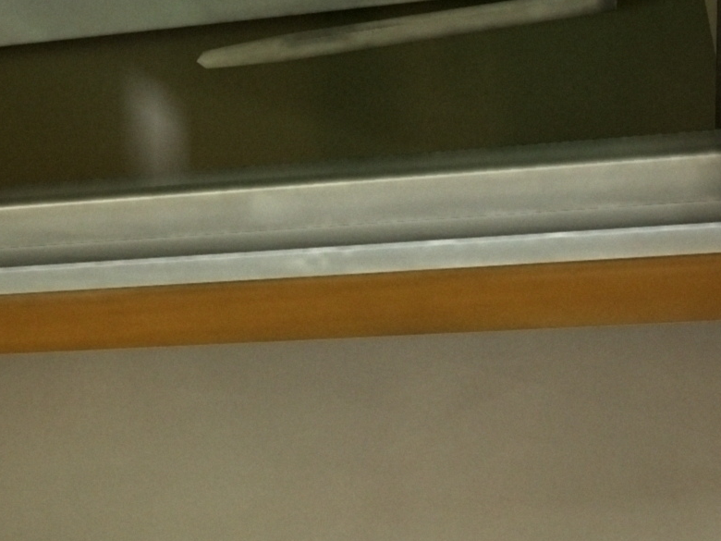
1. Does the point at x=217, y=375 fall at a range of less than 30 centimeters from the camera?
No.
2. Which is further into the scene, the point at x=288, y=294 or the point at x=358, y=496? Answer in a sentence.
Checking the point at x=288, y=294 against the point at x=358, y=496, the farther from the camera turns out to be the point at x=358, y=496.
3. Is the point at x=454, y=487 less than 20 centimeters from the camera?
No.
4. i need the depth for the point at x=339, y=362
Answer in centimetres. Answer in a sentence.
From the lens, the point at x=339, y=362 is about 41.2 centimeters away.
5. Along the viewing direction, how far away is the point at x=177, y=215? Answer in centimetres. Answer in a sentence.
Looking through the camera, the point at x=177, y=215 is about 30.1 centimeters away.
